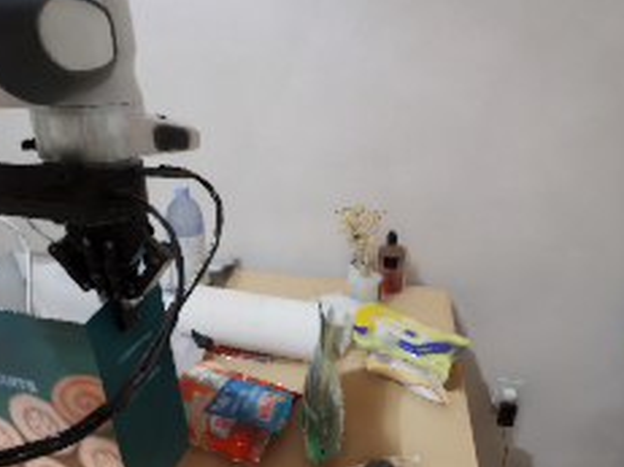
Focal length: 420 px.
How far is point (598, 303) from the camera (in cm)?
102.5
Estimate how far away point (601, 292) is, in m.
1.015
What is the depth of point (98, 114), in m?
0.339
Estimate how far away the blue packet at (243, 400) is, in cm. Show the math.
Real span ≈ 12.0 cm
Opposite edges: (216, 393), (288, 413)
Apparent span = √((288 - 216)² + (413 - 393)²) = 75 px
Depth = focal length × real span / apparent span = 420 × 12.0 / 75 = 67.2 cm
